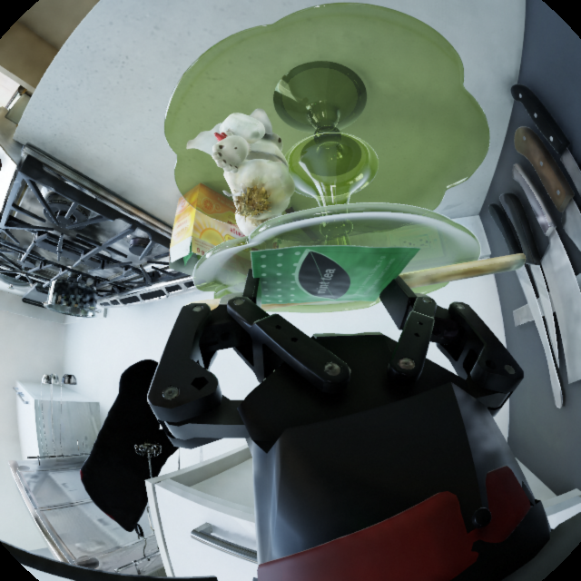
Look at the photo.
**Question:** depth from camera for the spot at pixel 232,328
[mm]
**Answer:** Roughly 117 millimetres.

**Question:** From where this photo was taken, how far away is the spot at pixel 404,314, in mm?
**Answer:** Roughly 135 millimetres.

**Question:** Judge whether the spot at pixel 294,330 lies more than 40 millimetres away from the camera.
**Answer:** Yes.

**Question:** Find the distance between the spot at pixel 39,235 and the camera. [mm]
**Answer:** Roughly 426 millimetres.

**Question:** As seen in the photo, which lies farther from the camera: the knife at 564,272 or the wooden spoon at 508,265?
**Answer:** The knife.

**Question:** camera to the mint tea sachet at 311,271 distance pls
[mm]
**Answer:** Roughly 139 millimetres.

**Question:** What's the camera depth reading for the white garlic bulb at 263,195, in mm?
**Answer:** Roughly 179 millimetres.

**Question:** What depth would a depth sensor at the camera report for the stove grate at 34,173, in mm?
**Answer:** Roughly 245 millimetres.

